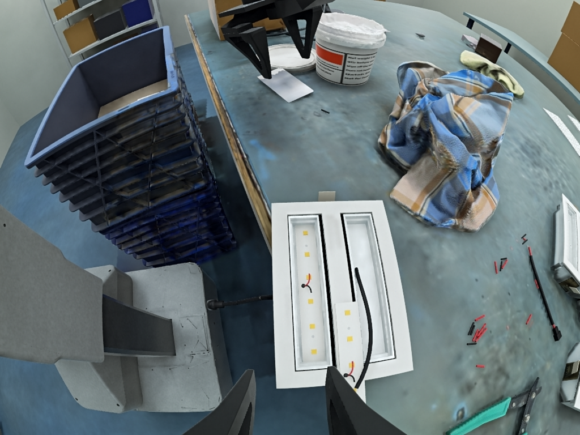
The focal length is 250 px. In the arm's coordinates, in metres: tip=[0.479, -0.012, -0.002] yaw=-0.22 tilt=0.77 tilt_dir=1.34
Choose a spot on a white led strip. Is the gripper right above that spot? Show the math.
White led strip: at (352, 346)
Going straight down, the gripper lands at: (288, 367)
Gap right in the image: about 0.046 m
Gap up in the image: about 0.013 m
Image right, in the arm's axes = (cos(yaw), sin(yaw)) = (cos(-0.22), sin(-0.22)) = (0.976, -0.218)
Image up, in the arm's axes = (-sin(yaw), cos(yaw)) = (0.218, 0.976)
Move = gap right * image right + gap up * image up = 0.046 * (0.976, -0.218) + 0.013 * (0.218, 0.976) = (0.048, 0.003) m
New position = tip + move = (0.479, -0.012) + (0.048, 0.003) = (0.527, -0.009) m
Distance to move = sqrt(0.048^2 + 0.003^2) = 0.048 m
Lined up (within 0.02 m)? 0.048 >= 0.02, so no
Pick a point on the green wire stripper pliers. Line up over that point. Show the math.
Green wire stripper pliers: at (465, 427)
Going straight down, the gripper lands at: (288, 367)
Gap right in the image: about 0.168 m
Gap up in the image: about -0.091 m
Image right, in the arm's axes = (cos(yaw), sin(yaw)) = (cos(-0.22), sin(-0.22)) = (0.976, -0.218)
Image up, in the arm's axes = (-sin(yaw), cos(yaw)) = (0.218, 0.976)
Move = gap right * image right + gap up * image up = 0.168 * (0.976, -0.218) + (-0.091) * (0.218, 0.976) = (0.144, -0.125) m
New position = tip + move = (0.479, -0.012) + (0.144, -0.125) = (0.623, -0.137) m
Distance to move = sqrt(0.144^2 + (-0.125)^2) = 0.191 m
Already lined up (within 0.02 m)? 0.191 >= 0.02, so no
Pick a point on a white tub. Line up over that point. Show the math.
White tub: at (342, 64)
Going straight down, the gripper lands at: (288, 367)
Gap right in the image: about 0.087 m
Gap up in the image: about 0.406 m
Image right, in the arm's axes = (cos(yaw), sin(yaw)) = (cos(-0.22), sin(-0.22)) = (0.976, -0.218)
Image up, in the arm's axes = (-sin(yaw), cos(yaw)) = (0.218, 0.976)
Move = gap right * image right + gap up * image up = 0.087 * (0.976, -0.218) + 0.406 * (0.218, 0.976) = (0.173, 0.377) m
New position = tip + move = (0.479, -0.012) + (0.173, 0.377) = (0.652, 0.365) m
Distance to move = sqrt(0.173^2 + 0.377^2) = 0.415 m
Already lined up (within 0.02 m)? 0.415 >= 0.02, so no
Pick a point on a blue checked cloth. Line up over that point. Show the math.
Blue checked cloth: at (449, 115)
Going straight down, the gripper lands at: (288, 367)
Gap right in the image: about 0.167 m
Gap up in the image: about 0.212 m
Image right, in the arm's axes = (cos(yaw), sin(yaw)) = (cos(-0.22), sin(-0.22)) = (0.976, -0.218)
Image up, in the arm's axes = (-sin(yaw), cos(yaw)) = (0.218, 0.976)
Move = gap right * image right + gap up * image up = 0.167 * (0.976, -0.218) + 0.212 * (0.218, 0.976) = (0.209, 0.171) m
New position = tip + move = (0.479, -0.012) + (0.209, 0.171) = (0.688, 0.159) m
Distance to move = sqrt(0.209^2 + 0.171^2) = 0.270 m
Already lined up (within 0.02 m)? 0.270 >= 0.02, so no
